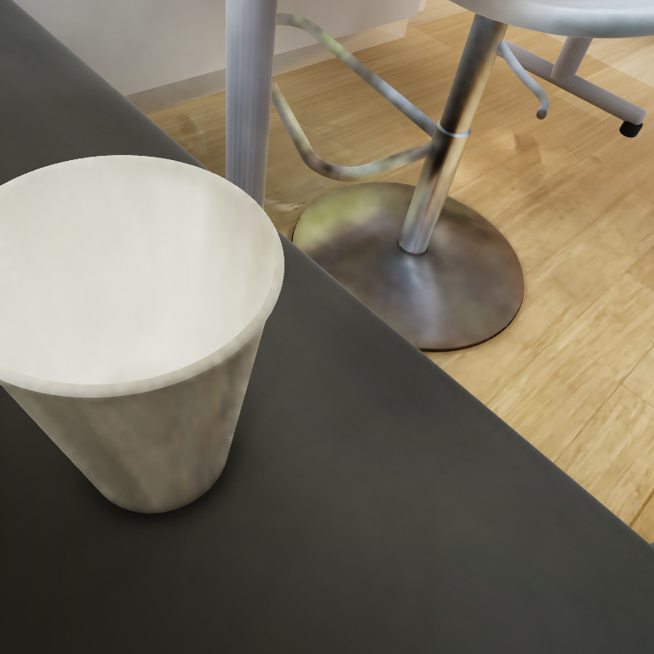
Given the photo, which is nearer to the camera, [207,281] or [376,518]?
[207,281]

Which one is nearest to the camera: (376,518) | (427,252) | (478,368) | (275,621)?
(275,621)

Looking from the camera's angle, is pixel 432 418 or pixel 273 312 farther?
pixel 273 312

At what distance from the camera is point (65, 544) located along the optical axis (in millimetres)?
205

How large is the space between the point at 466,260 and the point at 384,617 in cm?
98.4

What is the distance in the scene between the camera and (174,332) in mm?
225

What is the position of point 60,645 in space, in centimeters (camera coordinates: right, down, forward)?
(-9.1, 10.8, 18.5)

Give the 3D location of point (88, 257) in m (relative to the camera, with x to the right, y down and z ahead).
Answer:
(-0.082, -0.024, 0.189)

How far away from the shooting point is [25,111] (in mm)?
380

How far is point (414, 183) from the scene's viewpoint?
4.320ft

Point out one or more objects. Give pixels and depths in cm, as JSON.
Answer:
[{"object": "cup", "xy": [169, 271], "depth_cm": 20.2}, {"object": "stool", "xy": [352, 231], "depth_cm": 112.9}]

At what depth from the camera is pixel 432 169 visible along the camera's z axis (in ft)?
3.123

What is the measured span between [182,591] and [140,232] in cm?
13.1

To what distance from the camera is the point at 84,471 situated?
184 millimetres

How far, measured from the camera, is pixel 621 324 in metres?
1.108

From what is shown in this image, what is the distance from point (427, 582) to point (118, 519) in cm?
12.5

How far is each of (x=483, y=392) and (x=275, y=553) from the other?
2.595ft

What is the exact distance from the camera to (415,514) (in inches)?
9.24
